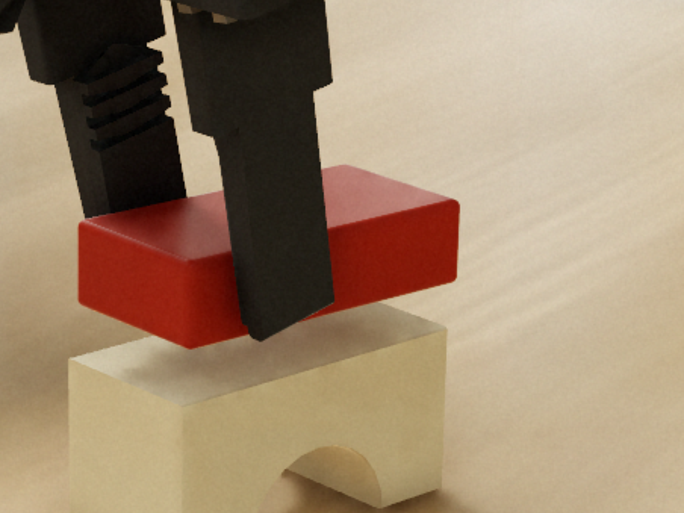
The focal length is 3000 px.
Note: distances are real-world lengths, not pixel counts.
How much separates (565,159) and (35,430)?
21.8 centimetres

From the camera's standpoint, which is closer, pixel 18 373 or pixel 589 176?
pixel 18 373

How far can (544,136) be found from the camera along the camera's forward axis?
0.750m

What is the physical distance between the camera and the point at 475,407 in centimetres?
56.8

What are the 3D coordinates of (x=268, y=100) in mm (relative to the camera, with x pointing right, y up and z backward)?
(-11, 24, -464)

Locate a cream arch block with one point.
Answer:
(177, 474)

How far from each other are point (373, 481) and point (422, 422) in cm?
1.4

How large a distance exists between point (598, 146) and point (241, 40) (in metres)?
0.298

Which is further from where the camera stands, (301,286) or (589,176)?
(589,176)

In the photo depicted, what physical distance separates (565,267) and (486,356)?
0.061m

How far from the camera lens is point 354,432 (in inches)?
20.02

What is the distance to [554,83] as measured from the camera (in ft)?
2.626

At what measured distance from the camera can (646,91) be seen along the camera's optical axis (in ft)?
2.609

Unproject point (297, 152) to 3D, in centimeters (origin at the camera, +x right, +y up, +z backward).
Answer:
(-0.7, 1.6, -47.2)

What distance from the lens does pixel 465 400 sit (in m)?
0.572

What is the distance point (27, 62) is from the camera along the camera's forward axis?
19.30 inches

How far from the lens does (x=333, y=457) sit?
0.522m

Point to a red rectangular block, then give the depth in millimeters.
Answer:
(165, 294), 480 millimeters
